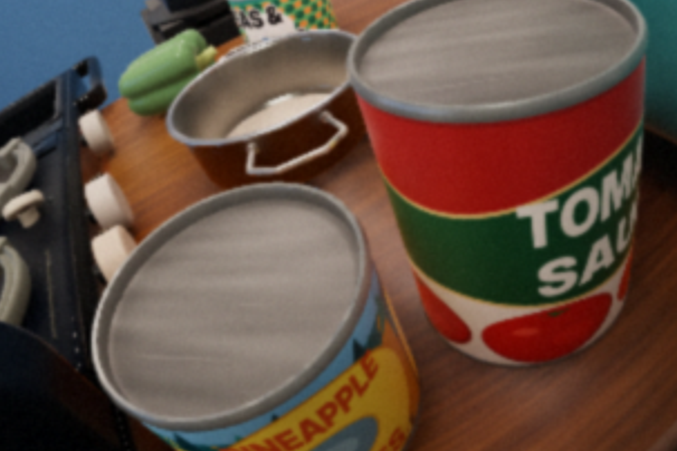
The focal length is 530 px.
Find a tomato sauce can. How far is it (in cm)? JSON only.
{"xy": [519, 235], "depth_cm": 10.2}
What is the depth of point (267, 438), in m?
0.087
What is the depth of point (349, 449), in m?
0.102
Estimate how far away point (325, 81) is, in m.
0.281
